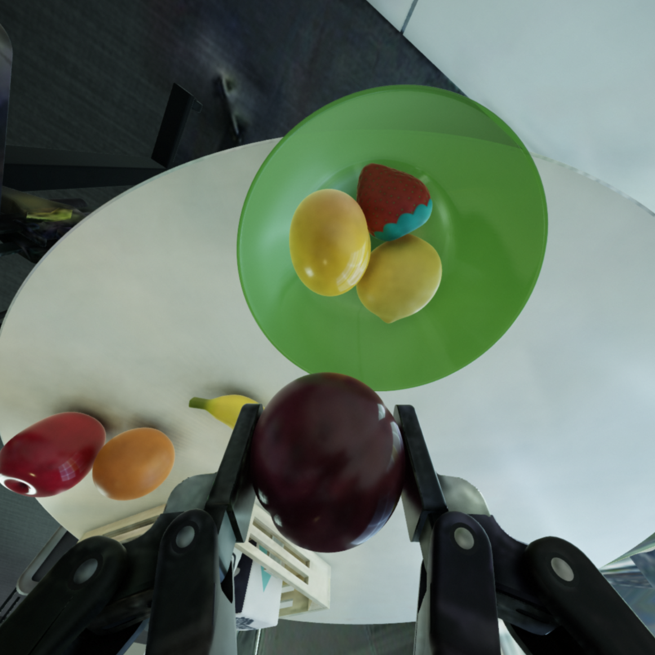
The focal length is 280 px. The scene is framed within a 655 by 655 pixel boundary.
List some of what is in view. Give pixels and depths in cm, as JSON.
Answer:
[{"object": "red apple", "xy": [64, 443], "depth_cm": 27.8}, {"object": "lemon", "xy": [417, 266], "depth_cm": 17.2}, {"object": "glossy yellow fruit", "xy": [341, 249], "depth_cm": 15.0}, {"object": "dark plum", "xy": [313, 472], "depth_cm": 7.3}, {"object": "strawberry", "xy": [397, 204], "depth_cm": 16.0}]

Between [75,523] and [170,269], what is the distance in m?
0.488

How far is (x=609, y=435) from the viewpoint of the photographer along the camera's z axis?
0.311 metres

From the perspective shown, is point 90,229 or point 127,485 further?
point 127,485

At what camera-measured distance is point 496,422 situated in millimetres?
307

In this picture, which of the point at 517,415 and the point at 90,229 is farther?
the point at 517,415

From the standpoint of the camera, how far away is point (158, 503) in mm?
407

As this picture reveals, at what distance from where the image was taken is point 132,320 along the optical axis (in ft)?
0.849

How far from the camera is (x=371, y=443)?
0.257 ft

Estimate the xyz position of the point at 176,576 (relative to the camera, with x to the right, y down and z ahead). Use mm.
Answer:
(-31, 52, 59)

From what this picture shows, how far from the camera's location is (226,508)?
74 mm

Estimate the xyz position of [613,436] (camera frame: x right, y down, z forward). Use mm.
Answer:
(329, 124, 311)

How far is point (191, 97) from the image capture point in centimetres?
93.5

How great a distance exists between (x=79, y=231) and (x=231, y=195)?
12.7 centimetres

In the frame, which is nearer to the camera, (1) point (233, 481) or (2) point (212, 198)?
(1) point (233, 481)

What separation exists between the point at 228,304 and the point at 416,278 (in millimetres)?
163

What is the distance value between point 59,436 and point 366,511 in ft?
1.142

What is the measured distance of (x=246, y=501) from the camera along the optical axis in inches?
3.39
